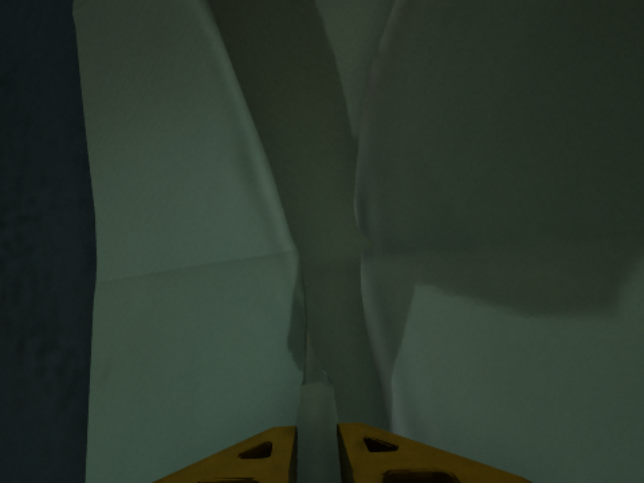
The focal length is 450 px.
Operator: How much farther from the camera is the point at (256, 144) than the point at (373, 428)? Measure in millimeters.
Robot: 31 mm
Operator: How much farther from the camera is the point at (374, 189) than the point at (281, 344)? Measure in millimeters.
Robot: 24 mm
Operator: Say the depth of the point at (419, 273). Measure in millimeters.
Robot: 127 mm
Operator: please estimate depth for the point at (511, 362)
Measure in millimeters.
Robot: 115 mm
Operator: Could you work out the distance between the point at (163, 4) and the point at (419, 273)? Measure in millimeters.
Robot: 108 mm
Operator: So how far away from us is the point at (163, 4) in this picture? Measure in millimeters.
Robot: 130 mm
